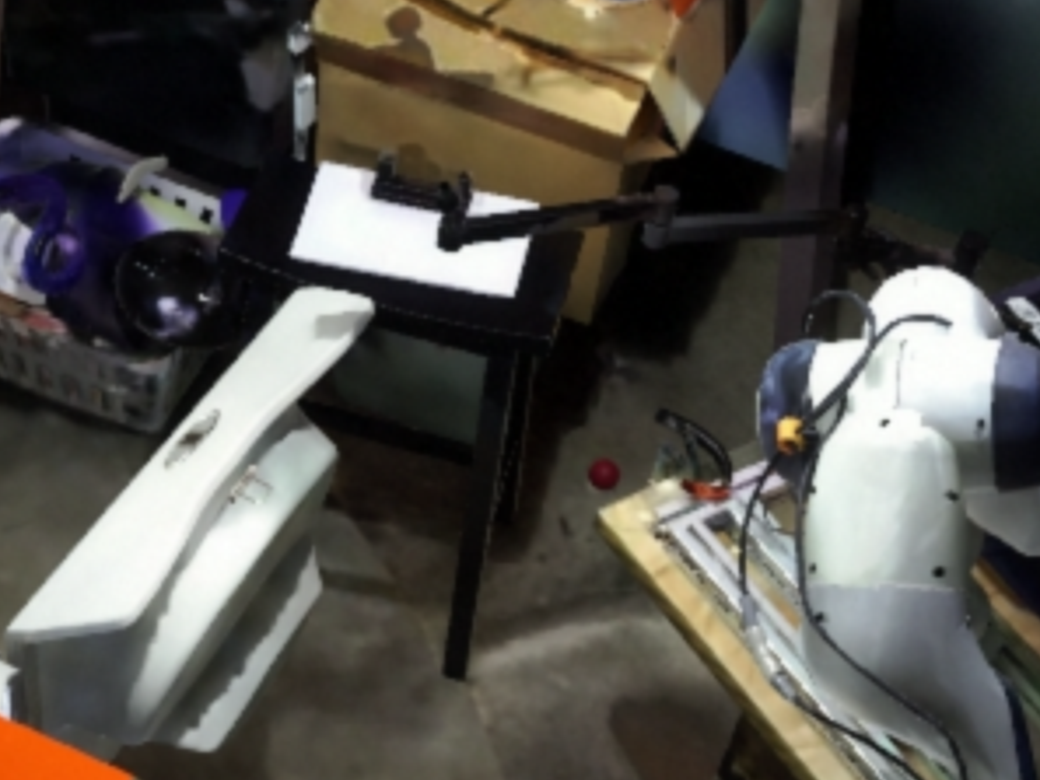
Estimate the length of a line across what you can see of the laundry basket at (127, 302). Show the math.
True size: about 44.6 cm
Edge pixels: (29, 398), (120, 147)
Size in pixels = sqrt((120 - 29)^2 + (398 - 147)^2) = 267 px
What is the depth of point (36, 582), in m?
2.69
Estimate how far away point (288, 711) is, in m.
2.61
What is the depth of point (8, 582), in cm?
267.7
